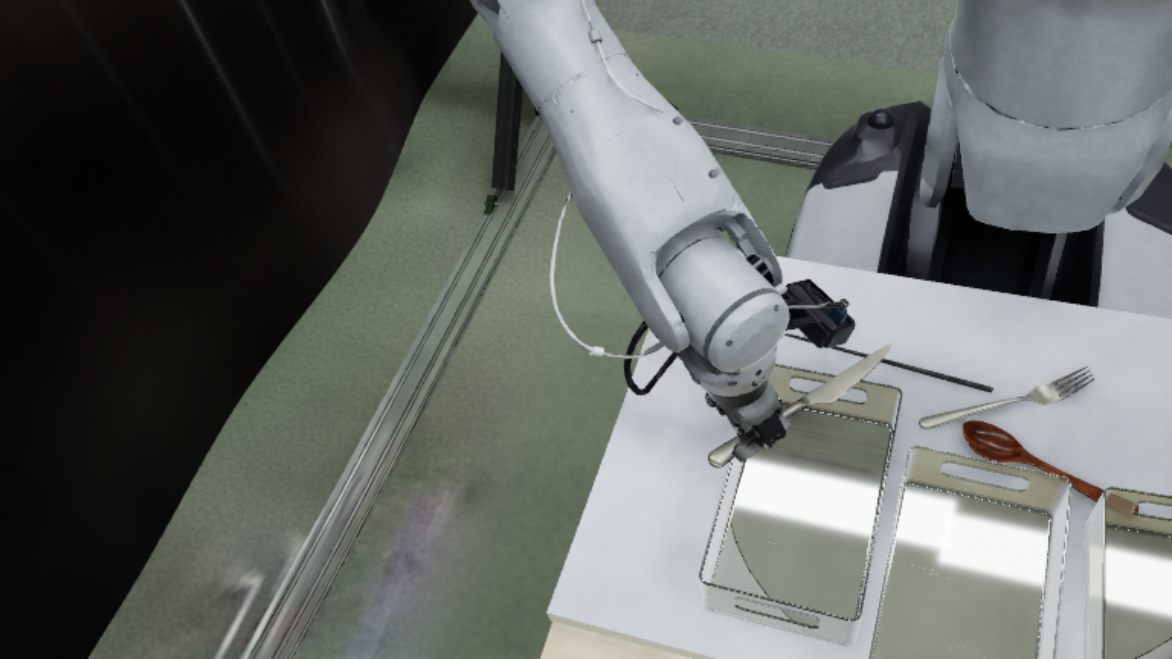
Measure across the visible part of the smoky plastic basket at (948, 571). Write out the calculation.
Real size ~ 16.7 cm
Opposite edges: (888, 551), (1063, 583)
Apparent size = sqrt((1063 - 888)**2 + (583 - 551)**2) = 178 px
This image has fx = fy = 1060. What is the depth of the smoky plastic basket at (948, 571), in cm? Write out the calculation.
Distance = focal length * real size / apparent size = 1060 * 16.7 / 178 = 99.4 cm
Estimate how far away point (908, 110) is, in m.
1.819
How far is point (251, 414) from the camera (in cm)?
204.5
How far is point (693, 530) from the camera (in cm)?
111.8
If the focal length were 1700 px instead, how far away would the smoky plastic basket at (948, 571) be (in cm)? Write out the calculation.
Distance = focal length * real size / apparent size = 1700 * 16.7 / 178 = 159.5 cm
